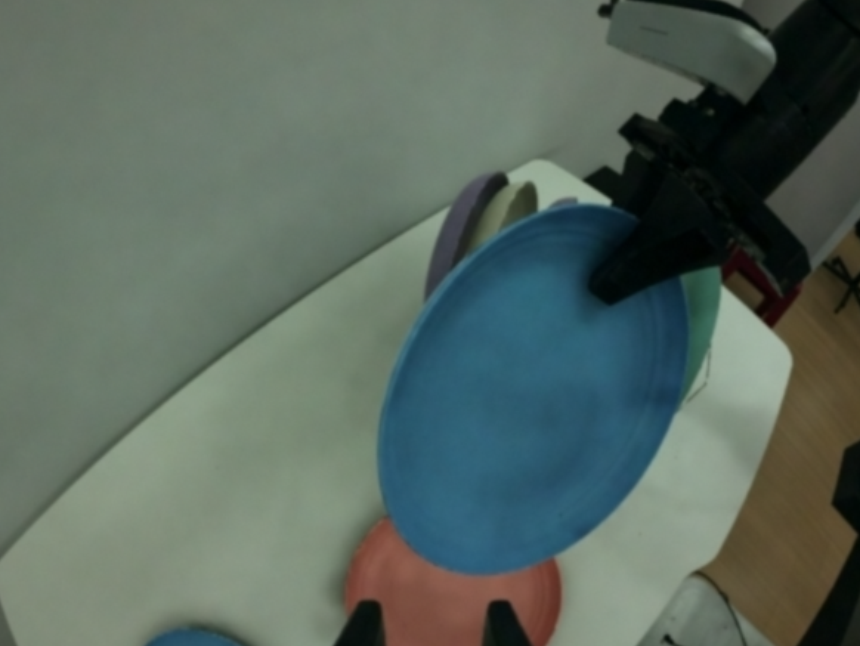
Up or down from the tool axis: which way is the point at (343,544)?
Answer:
To aim directly at the point at (343,544), the end effector must shift, in its own frame, down.
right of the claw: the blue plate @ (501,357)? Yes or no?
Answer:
Yes
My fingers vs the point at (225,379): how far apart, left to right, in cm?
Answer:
25.9 cm to the left to line up with the point at (225,379).
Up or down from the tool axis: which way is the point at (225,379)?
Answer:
For pointing at the point at (225,379), the required vertical shift in the gripper frame is down.
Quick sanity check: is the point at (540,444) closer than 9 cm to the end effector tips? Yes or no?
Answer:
No
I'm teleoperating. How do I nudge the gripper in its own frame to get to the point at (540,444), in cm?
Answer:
Using the gripper's own axes, the move from the fingertips to the point at (540,444) is 5.7 cm to the right, 1.9 cm down and 12.8 cm forward.
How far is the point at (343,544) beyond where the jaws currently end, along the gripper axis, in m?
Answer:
Something like 0.224 m.
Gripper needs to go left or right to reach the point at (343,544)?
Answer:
That's left.
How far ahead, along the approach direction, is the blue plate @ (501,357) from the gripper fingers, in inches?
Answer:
Approximately 4.4 in.
